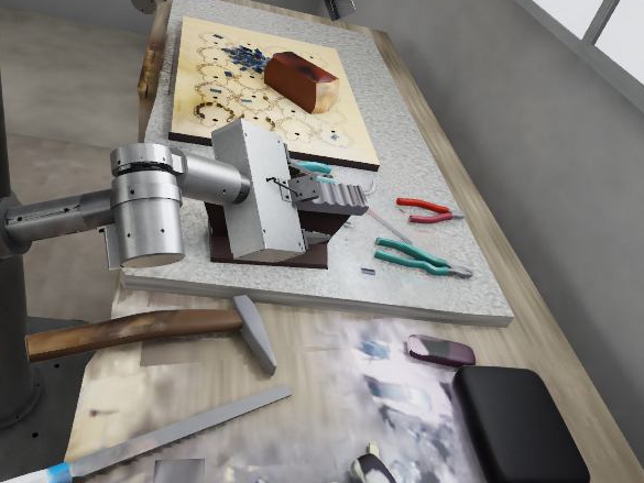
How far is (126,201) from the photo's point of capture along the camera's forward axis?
0.46 m

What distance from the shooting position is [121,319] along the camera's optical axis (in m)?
0.72

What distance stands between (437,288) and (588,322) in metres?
0.36

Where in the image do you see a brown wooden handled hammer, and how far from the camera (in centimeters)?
[107, 335], 69.3 centimeters

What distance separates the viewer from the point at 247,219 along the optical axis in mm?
605

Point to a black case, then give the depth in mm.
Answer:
(511,452), 702 mm

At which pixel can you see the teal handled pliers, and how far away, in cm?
(430,263), 96.1 cm

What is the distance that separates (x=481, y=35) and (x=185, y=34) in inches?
32.02

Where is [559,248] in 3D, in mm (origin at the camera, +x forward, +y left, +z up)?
(1178, -496, -14)

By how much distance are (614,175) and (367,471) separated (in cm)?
74.7

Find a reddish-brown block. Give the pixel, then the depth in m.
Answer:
(292,80), 1.236 m

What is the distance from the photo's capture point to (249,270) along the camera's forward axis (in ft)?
2.76

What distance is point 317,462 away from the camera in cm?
66.4

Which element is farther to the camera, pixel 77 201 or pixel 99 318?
pixel 99 318

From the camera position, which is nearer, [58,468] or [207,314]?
[58,468]

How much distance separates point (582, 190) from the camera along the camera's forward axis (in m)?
1.13

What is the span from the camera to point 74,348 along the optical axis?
2.213 feet

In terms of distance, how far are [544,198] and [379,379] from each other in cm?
67.9

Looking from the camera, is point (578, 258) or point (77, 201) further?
point (578, 258)

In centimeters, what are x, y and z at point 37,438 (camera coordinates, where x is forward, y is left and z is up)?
(126.4, 62.5, -43.4)

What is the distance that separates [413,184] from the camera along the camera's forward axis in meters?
1.16
